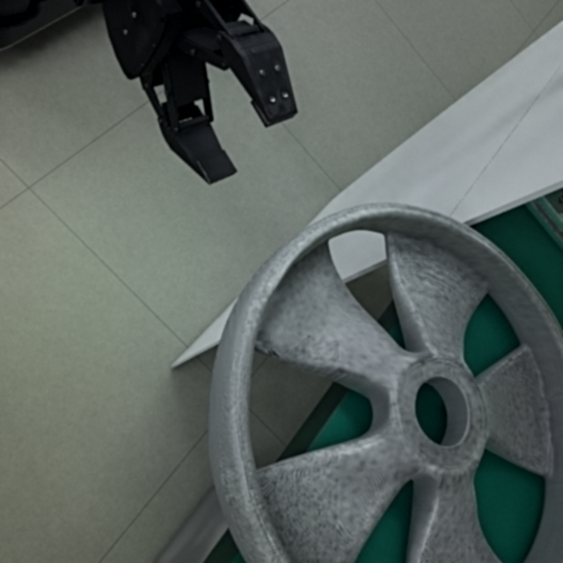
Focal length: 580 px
What's the as-the-crow-flies distance from the spot at (15, 556) to the gray spoked wheel near (458, 264)?
About 93.9 centimetres
How far apart are the spot at (450, 556) and the spot at (213, 434) in real space, point to point?
About 18.2 centimetres
Give the range difference of the spot at (234, 124) relative to the gray spoked wheel near (458, 264).
About 96.7 centimetres
How far is the spot at (308, 187) from where the picture was taken?
About 147.6 centimetres
How far does the spot at (77, 29) lie from the point of view of this shot?
About 127.8 centimetres
Distance of the spot at (15, 556) from the lens?
About 99.1 centimetres
